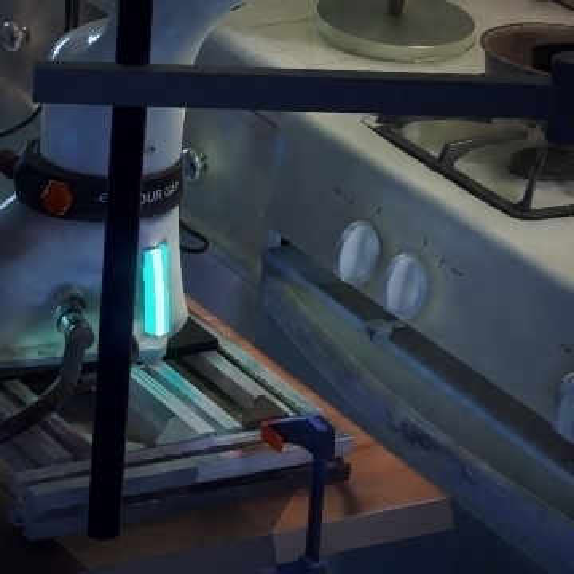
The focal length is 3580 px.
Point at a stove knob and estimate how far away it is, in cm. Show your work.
Position in the image: (365, 236)
Edges: (345, 280), (373, 225)
Size in the image = sqrt((373 - 345)**2 + (280 - 225)**2) = 62 px
Actual size ~ 5.3 cm
Distance from the camera = focal length * actual size / size in the image = 3580 * 5.3 / 62 = 306.0 cm
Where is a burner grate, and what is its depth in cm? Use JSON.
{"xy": [479, 190], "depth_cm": 303.6}
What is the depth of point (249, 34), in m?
3.383
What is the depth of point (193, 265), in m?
3.481
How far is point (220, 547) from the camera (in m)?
2.593
